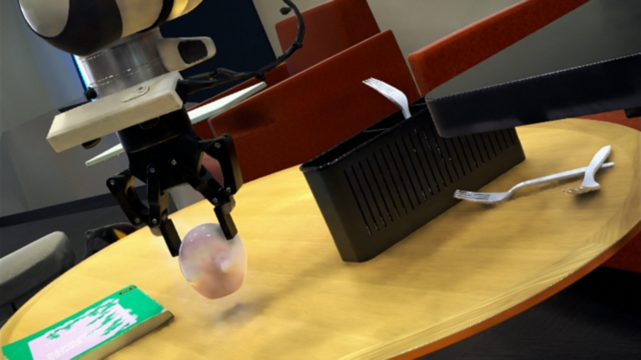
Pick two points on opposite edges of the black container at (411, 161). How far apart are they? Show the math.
Actual span ~ 10.9 cm
Endpoints: (385, 116), (432, 198)
Span in pixels = sqrt((432 - 385)**2 + (198 - 116)**2) = 95 px
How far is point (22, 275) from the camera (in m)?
2.631
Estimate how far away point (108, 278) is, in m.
1.376
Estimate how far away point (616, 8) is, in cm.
40.4
